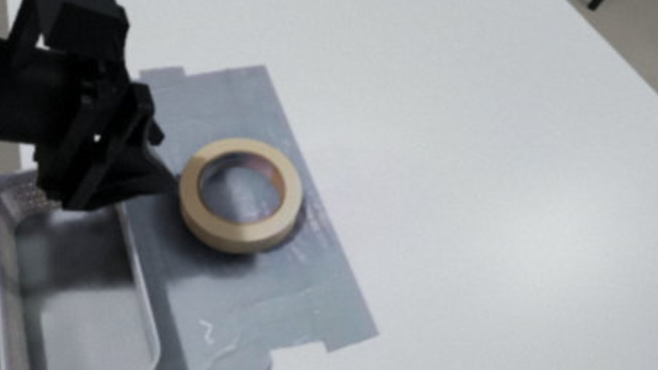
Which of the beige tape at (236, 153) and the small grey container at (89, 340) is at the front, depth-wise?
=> small grey container
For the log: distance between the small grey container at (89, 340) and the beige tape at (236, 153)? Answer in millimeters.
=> 200
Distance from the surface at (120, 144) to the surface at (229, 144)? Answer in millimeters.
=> 198
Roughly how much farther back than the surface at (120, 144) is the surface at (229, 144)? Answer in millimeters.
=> 196
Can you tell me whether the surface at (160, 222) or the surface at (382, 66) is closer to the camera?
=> surface at (160, 222)
